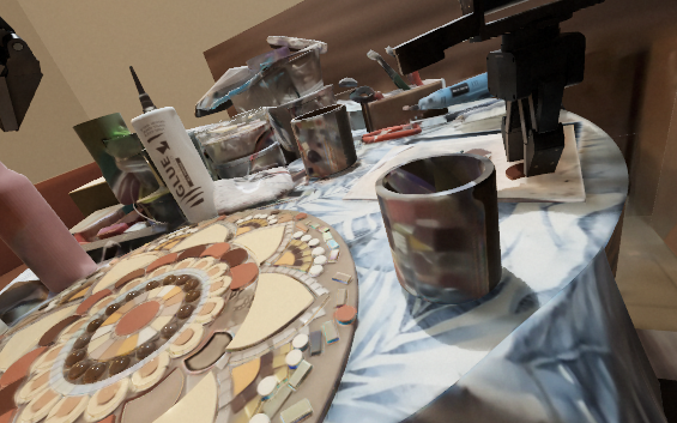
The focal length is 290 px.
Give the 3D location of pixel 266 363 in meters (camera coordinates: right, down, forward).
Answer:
(-0.055, 0.113, 0.211)

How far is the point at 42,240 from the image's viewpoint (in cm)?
39.5

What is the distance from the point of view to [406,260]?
0.228m

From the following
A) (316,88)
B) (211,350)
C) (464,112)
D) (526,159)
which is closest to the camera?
(211,350)

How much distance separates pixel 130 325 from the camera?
289 mm

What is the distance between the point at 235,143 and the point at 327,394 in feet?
1.762

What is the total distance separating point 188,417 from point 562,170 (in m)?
0.429

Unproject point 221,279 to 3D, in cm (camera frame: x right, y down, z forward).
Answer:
(-13.9, 8.0, 32.5)

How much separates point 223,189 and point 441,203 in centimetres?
45.7

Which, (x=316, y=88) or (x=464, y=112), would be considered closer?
(x=464, y=112)

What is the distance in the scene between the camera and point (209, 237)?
1.441ft

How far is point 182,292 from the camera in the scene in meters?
0.320

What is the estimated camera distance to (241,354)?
8.84 inches

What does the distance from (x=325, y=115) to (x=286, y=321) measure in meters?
0.389

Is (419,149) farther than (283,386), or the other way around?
(419,149)

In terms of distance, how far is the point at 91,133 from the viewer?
19.77 inches

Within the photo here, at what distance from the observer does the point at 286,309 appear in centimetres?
25.6
